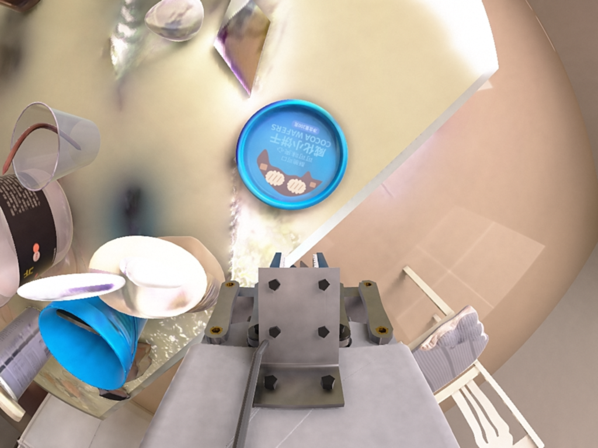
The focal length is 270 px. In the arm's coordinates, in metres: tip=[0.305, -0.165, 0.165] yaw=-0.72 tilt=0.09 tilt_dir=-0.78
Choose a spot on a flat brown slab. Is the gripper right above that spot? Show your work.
Flat brown slab: pixel (237, 30)
Spot straight below the gripper: (291, 231)
Error right in the picture ≈ -0.055 m
Error up in the picture ≈ 0.225 m
Picture right, in the arm's axes = (cos(yaw), sin(yaw)) = (cos(-0.72), sin(-0.72)) = (0.752, -0.659)
Picture up, in the arm's axes = (-sin(yaw), cos(yaw)) = (0.659, 0.752)
Move = error right * picture right + error up * picture up = -0.055 * (0.752, -0.659) + 0.225 * (0.659, 0.752) = (0.107, 0.205) m
Goal = tip + move = (0.305, -0.165) + (0.107, 0.205) = (0.412, 0.040) m
Length of the move = sqrt(0.107^2 + 0.205^2) = 0.231 m
Lined up (within 0.02 m)? 0.231 >= 0.02, so no
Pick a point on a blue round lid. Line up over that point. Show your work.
Blue round lid: pixel (295, 139)
Spot straight below the gripper: (291, 231)
Error right in the picture ≈ 0.005 m
Error up in the picture ≈ 0.102 m
Picture right, in the arm's axes = (cos(yaw), sin(yaw)) = (cos(-0.72), sin(-0.72)) = (0.752, -0.659)
Picture up, in the arm's axes = (-sin(yaw), cos(yaw)) = (0.659, 0.752)
Move = error right * picture right + error up * picture up = 0.005 * (0.752, -0.659) + 0.102 * (0.659, 0.752) = (0.071, 0.073) m
Goal = tip + move = (0.305, -0.165) + (0.071, 0.073) = (0.376, -0.092) m
Length of the move = sqrt(0.071^2 + 0.073^2) = 0.102 m
Lined up already (within 0.02 m)? 0.102 >= 0.02, so no
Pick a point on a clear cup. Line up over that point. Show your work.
Clear cup: pixel (48, 158)
Spot straight below the gripper: (291, 231)
Error right in the picture ≈ -0.288 m
Error up in the picture ≈ 0.109 m
Picture right, in the arm's axes = (cos(yaw), sin(yaw)) = (cos(-0.72), sin(-0.72)) = (0.752, -0.659)
Picture up, in the arm's axes = (-sin(yaw), cos(yaw)) = (0.659, 0.752)
Move = error right * picture right + error up * picture up = -0.288 * (0.752, -0.659) + 0.109 * (0.659, 0.752) = (-0.145, 0.272) m
Goal = tip + move = (0.305, -0.165) + (-0.145, 0.272) = (0.160, 0.107) m
Length of the move = sqrt((-0.145)^2 + 0.272^2) = 0.308 m
Lined up already (within 0.02 m)? 0.308 >= 0.02, so no
